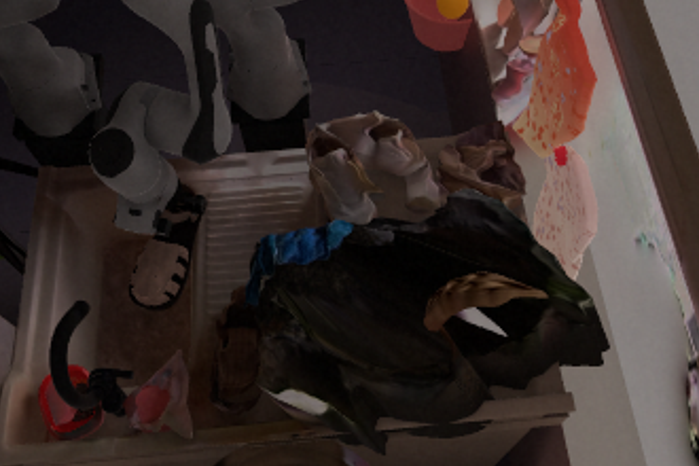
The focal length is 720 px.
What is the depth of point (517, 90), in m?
1.861
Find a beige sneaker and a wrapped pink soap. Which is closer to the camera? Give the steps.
Beige sneaker: pixel (395, 142), depth ~ 143.0 cm
Wrapped pink soap: pixel (153, 405), depth ~ 124.9 cm
Depths: 124.9 < 143.0
Closer: wrapped pink soap
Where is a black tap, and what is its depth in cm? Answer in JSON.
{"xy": [64, 388], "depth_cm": 106.5}
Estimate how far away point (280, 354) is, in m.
1.149
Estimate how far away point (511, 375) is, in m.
1.270
